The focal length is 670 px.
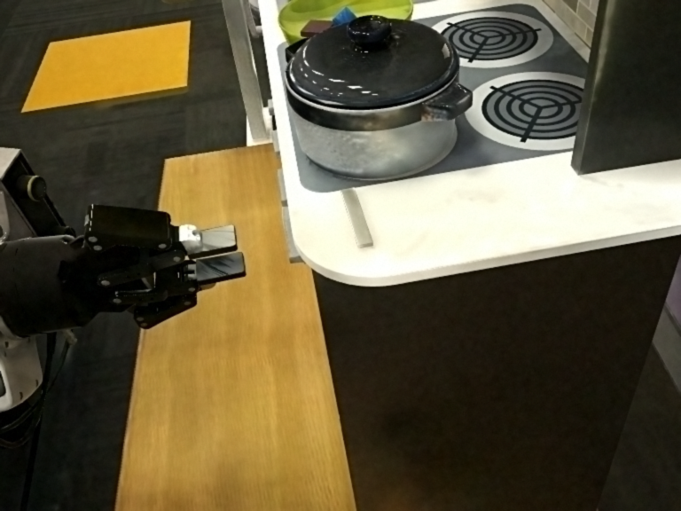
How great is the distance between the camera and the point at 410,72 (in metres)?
0.44

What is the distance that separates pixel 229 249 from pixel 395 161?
0.467ft

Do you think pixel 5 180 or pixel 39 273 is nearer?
pixel 39 273

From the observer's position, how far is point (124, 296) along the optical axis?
0.52m

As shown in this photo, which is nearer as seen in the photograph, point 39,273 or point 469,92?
point 469,92

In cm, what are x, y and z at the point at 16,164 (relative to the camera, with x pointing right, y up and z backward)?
(-25.6, 7.2, -52.9)

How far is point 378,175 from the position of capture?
47.0 centimetres

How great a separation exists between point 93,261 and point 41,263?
3.7cm

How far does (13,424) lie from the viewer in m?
0.53

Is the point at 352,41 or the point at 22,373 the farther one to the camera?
the point at 22,373

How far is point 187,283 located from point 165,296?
0.02 m

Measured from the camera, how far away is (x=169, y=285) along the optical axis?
1.726 feet

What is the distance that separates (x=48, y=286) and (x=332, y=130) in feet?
0.77

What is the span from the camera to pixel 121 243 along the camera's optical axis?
1.555 ft

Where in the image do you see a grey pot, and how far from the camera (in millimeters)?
[409,125], 445 millimeters

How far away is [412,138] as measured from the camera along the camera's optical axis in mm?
454

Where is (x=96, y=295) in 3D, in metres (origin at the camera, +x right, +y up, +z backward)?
(-0.191, -0.031, -0.522)

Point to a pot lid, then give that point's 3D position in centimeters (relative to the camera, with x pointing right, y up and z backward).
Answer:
(418, 69), at (5.1, 12.2, -43.8)

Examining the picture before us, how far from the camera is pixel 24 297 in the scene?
0.48 metres

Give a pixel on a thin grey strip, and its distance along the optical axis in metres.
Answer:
[351,195], 0.461 metres
